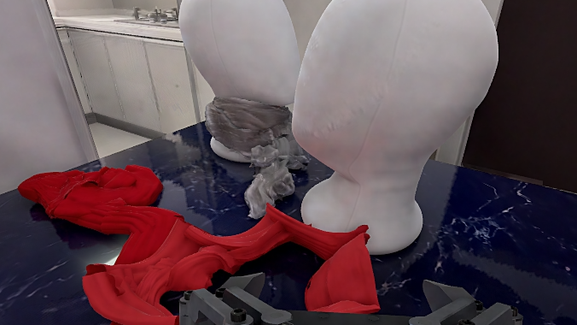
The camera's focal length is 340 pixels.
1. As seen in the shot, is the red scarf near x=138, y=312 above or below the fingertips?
Below
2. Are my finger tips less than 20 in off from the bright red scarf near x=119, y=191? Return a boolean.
True
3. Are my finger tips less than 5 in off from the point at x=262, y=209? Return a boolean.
False
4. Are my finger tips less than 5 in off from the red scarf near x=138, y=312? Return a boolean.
False
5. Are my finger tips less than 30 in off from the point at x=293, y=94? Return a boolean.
True
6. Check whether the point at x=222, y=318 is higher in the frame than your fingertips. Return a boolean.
False
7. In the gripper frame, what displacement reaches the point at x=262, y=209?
4.1 in left, then 0.5 in up, then 9.0 in forward
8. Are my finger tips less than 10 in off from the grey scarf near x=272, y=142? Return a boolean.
False
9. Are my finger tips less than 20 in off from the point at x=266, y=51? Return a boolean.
True
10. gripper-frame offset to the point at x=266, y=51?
4.4 in left, then 9.7 in up, then 12.0 in forward
